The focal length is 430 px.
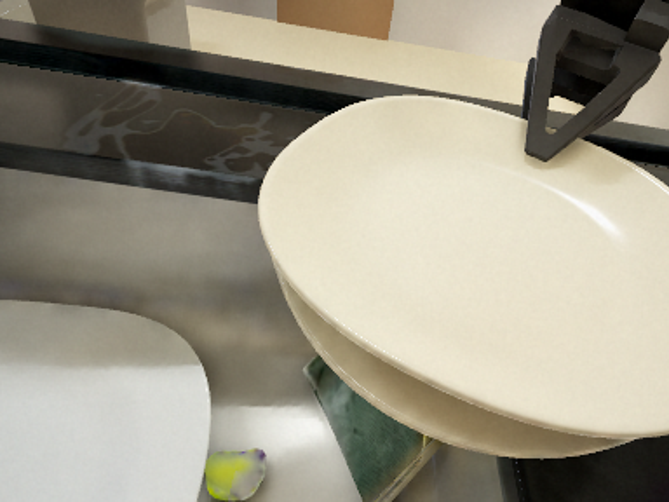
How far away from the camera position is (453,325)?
16.4cm

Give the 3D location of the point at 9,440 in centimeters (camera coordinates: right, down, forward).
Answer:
(-21.3, 12.5, 30.5)

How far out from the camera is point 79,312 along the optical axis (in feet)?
1.187

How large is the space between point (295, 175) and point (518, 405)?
130 mm

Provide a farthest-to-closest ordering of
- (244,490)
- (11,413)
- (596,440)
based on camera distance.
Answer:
(11,413)
(244,490)
(596,440)

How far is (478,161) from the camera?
25.3cm

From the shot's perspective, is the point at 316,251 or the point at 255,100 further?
the point at 255,100

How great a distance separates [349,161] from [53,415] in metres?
0.275

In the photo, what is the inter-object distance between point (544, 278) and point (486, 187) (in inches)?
2.70

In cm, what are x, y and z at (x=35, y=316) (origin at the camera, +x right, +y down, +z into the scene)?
(-23.1, 5.1, 35.7)

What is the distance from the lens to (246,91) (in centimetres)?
36.7

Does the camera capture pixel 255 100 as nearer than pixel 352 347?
No

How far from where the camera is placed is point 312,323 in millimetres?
157

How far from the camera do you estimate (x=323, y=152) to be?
8.59 inches

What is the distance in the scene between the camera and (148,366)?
1.093 feet

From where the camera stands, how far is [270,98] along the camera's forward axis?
368 millimetres

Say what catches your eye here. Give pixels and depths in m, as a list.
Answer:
- beige plate (506, 290): 0.180 m

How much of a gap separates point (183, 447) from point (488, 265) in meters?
0.232
